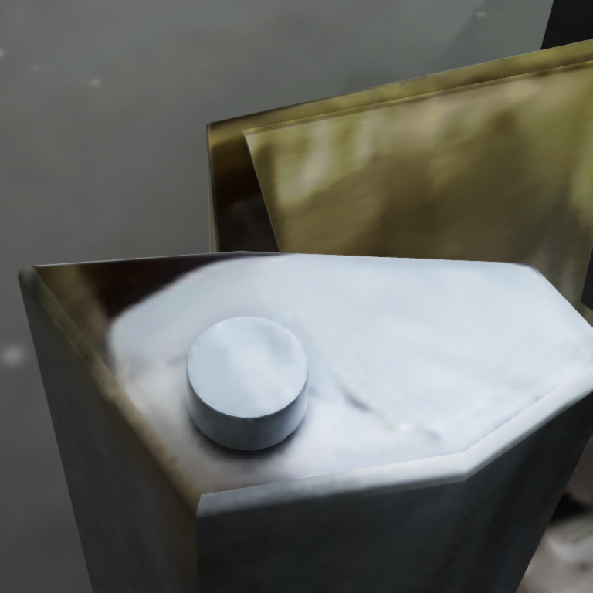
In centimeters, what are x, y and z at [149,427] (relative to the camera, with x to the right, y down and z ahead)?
(-4.7, 4.2, 38.7)

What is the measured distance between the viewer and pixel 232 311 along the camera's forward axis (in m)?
0.409

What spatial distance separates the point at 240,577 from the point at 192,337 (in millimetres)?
86

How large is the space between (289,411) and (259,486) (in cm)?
2.8

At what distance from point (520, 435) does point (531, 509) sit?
0.092 m

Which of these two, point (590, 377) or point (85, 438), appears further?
point (85, 438)

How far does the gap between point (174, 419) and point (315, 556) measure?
0.075 metres

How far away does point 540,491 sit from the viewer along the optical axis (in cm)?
46.8

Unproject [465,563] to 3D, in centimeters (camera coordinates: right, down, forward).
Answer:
(6.6, 10.4, 47.3)

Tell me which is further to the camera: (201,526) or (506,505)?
(506,505)

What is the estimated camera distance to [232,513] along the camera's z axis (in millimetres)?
379

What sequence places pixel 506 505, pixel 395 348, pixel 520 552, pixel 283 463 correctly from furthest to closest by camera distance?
pixel 520 552 → pixel 506 505 → pixel 395 348 → pixel 283 463

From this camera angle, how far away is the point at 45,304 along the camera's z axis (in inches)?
16.48

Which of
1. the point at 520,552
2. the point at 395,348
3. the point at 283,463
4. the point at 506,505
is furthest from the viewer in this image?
the point at 520,552

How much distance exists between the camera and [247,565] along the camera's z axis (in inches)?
16.23

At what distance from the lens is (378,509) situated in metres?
0.397

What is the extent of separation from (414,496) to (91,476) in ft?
0.520

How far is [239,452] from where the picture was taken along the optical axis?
0.377m

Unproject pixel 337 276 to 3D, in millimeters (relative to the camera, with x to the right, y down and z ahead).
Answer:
(14, -7, 419)

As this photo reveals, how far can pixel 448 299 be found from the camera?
415mm

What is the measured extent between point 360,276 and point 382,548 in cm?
9.5

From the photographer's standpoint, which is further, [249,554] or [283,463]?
[249,554]

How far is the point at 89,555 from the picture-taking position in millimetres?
607
